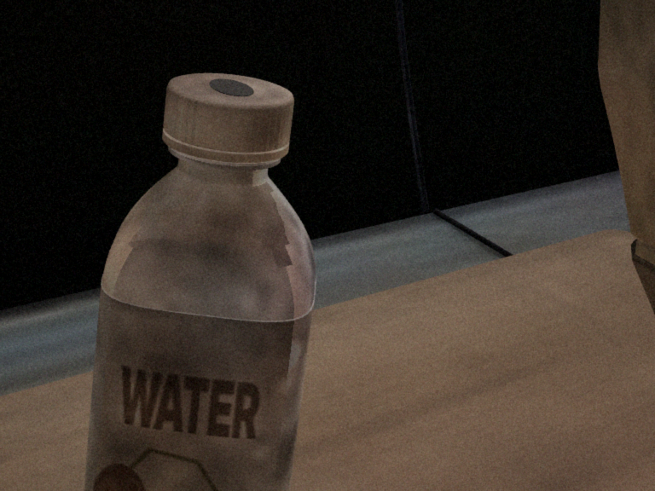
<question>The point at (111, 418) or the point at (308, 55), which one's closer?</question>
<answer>point at (111, 418)</answer>
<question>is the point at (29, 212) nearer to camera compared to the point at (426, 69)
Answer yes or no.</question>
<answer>Yes</answer>
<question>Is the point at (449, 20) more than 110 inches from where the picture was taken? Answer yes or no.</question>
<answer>No</answer>
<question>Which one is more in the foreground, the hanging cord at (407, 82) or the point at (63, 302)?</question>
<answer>point at (63, 302)</answer>
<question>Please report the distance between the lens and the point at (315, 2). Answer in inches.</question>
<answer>42.7</answer>
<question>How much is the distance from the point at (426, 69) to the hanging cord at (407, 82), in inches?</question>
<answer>3.4</answer>
